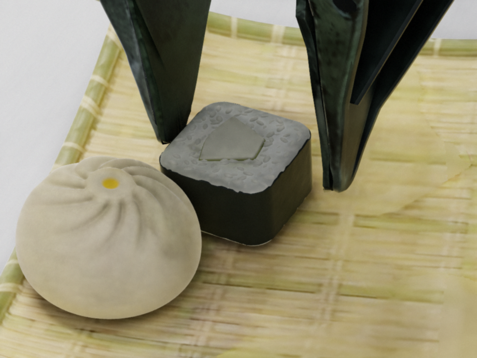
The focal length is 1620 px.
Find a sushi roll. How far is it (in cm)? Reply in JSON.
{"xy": [269, 161], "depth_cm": 52.1}
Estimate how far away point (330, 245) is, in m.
0.526
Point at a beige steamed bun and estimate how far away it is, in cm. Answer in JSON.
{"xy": [133, 259], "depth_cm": 48.7}
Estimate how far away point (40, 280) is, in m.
0.494
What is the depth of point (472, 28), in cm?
63.0
